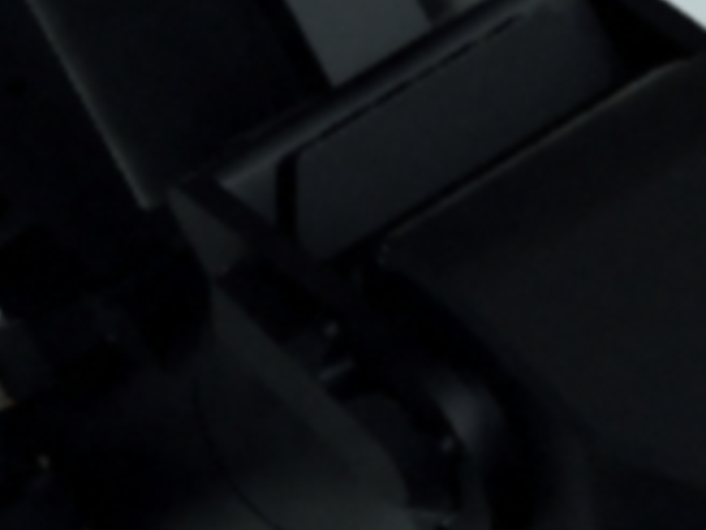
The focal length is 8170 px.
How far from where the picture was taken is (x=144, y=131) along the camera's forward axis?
1.210m

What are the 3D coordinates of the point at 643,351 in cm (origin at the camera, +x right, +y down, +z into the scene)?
(4.0, 1.2, 113.2)

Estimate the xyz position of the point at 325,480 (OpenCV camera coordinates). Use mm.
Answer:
(-4, 32, 1220)

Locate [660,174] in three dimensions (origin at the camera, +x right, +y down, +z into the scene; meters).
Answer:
(0.043, -0.013, 1.151)

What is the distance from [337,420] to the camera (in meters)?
1.159

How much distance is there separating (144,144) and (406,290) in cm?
7.7

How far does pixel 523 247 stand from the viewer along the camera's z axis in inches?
45.02

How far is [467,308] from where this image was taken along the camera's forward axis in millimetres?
1138

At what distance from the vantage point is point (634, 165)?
45.38 inches

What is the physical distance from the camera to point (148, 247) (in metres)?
1.275

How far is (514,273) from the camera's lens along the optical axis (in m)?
1.141

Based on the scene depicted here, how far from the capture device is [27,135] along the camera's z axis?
1278 mm

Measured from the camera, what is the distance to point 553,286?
1.139 metres
